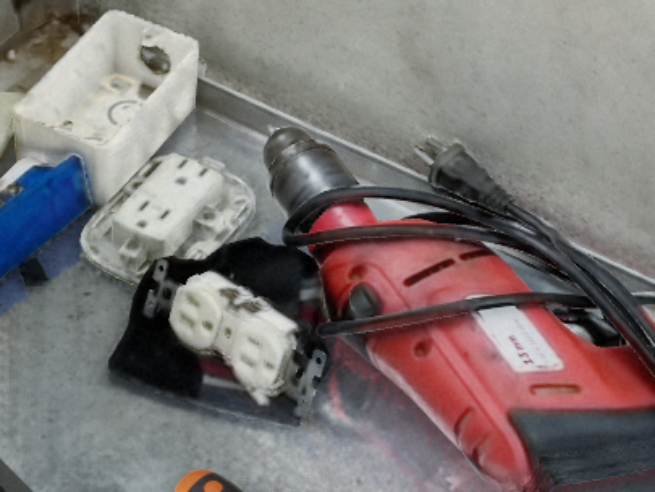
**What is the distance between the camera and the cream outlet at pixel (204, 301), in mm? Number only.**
1038

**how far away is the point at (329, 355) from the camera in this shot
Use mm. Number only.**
1052

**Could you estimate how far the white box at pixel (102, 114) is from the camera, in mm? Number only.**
1185

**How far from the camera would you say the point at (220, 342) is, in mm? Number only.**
1042

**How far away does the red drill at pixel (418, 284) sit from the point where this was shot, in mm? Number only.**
1023

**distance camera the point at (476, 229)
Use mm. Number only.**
1043

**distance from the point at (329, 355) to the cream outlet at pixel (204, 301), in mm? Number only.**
70

